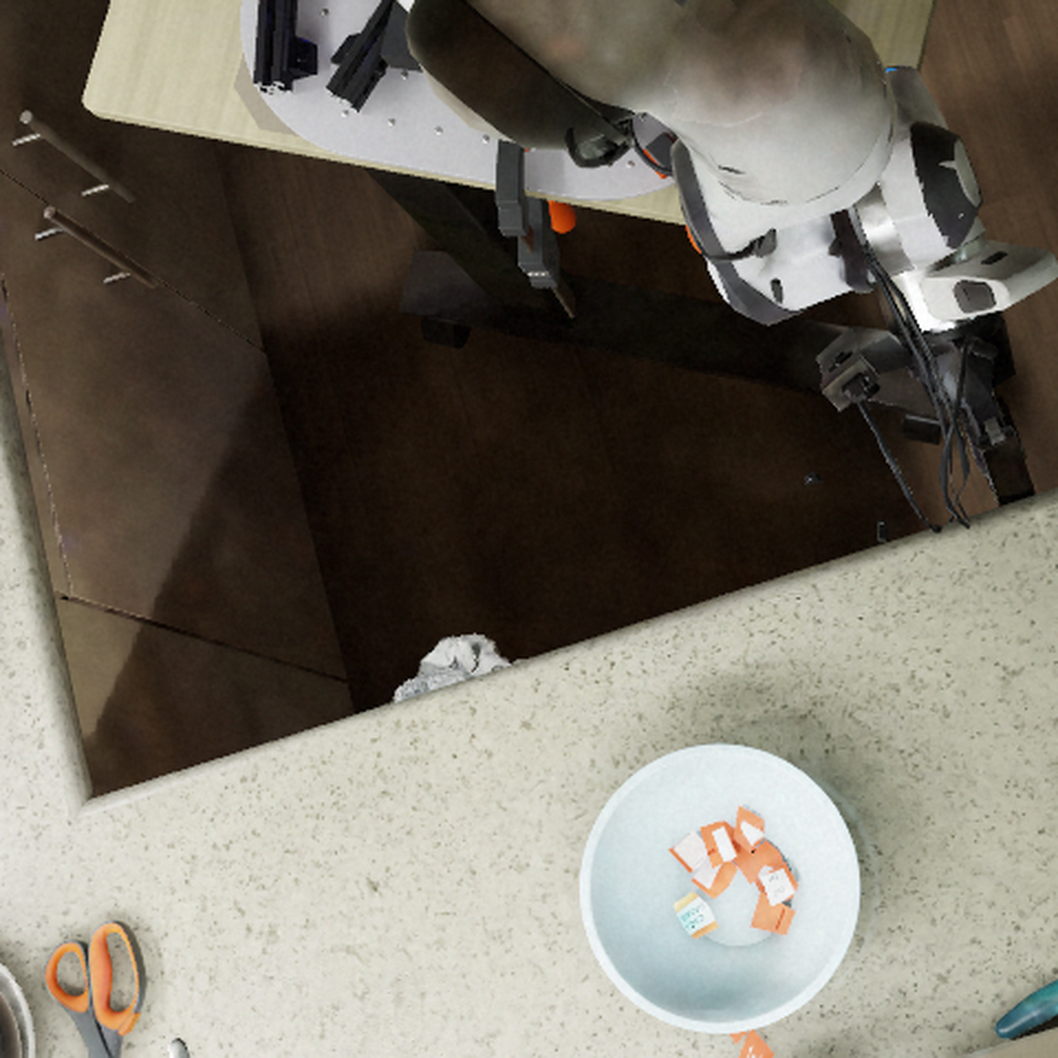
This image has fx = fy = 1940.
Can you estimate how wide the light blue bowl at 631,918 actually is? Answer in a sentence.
The estimated width of the light blue bowl at 631,918 is 18cm.

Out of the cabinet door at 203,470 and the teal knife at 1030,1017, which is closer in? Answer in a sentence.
In the depth comparison of the cabinet door at 203,470 and the teal knife at 1030,1017, the closer one is the teal knife.

